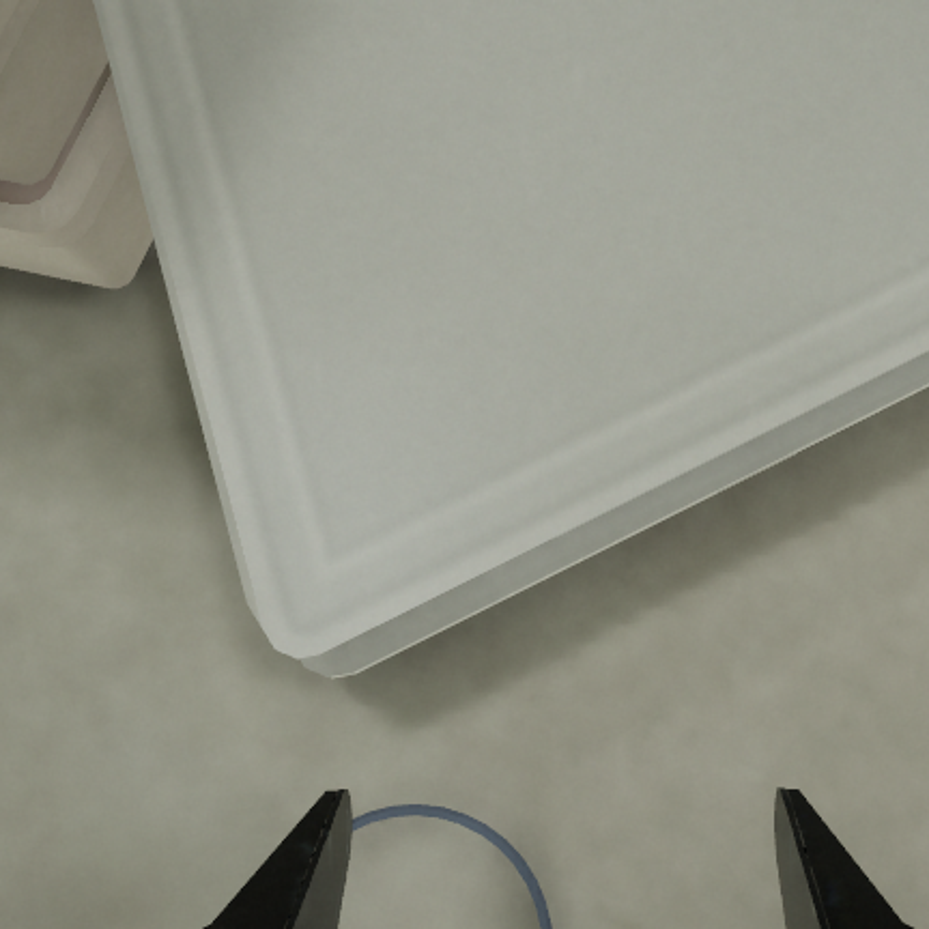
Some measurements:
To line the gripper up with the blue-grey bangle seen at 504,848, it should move 1 centimetre left and 7 centimetres down.
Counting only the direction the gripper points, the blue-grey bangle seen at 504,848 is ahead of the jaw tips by 9 centimetres.
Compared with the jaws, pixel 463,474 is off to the left.
